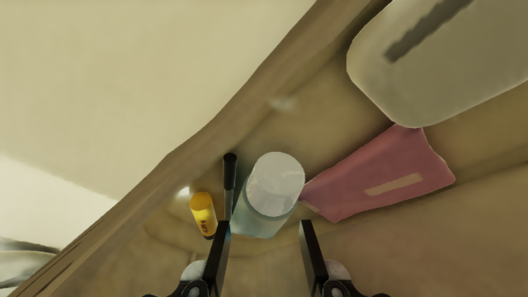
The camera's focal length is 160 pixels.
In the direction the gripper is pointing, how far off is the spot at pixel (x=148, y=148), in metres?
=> 0.006 m.
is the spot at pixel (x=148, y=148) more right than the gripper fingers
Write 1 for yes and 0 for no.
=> 0
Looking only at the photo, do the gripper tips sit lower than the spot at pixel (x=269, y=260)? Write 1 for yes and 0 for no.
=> 0.
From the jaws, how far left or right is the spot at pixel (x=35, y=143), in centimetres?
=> 14.9 cm to the left.
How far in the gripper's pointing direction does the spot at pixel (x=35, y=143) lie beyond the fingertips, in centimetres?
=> 0.9 cm.
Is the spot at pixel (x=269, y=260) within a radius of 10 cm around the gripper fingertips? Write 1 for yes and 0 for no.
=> 1
